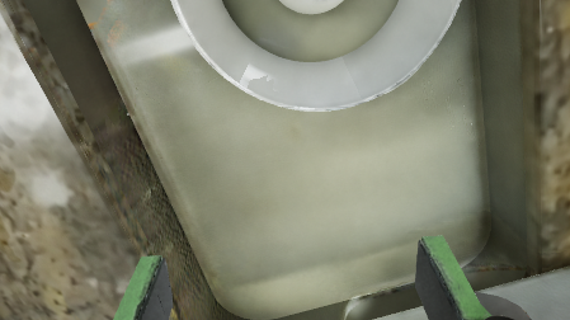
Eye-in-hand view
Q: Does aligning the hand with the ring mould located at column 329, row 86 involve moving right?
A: yes
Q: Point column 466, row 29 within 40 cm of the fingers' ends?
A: yes
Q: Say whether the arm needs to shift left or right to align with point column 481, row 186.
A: right
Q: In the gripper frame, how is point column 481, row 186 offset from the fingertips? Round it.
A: right: 18 cm; down: 9 cm; forward: 20 cm
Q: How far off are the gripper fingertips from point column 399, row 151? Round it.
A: 23 cm
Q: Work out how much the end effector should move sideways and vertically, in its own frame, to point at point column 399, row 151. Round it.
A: right: 10 cm; down: 5 cm
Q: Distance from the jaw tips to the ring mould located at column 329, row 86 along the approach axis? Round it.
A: 16 cm
